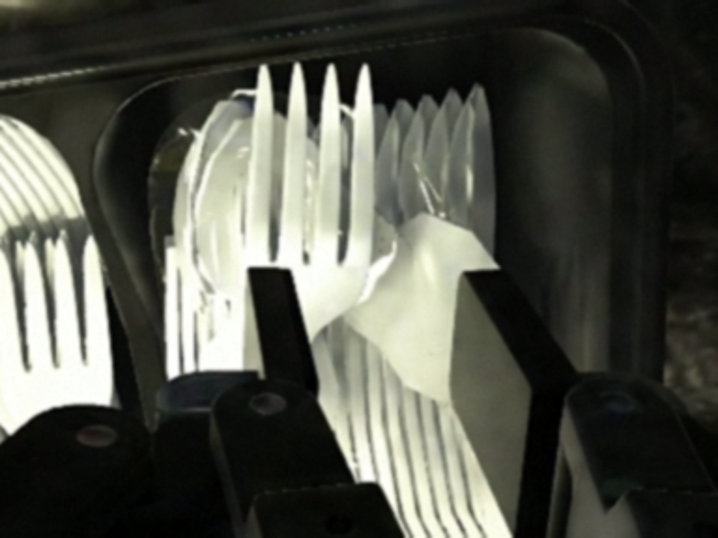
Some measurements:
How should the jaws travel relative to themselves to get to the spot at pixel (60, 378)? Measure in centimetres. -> Left 5.8 cm, down 6.1 cm, forward 9.7 cm
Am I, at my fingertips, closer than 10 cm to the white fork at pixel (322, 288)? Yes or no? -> Yes
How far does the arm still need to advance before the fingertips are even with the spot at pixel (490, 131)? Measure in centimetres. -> Roughly 12.2 cm
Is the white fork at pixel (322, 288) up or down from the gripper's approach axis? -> Down
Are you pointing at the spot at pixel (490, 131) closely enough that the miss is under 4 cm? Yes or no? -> No
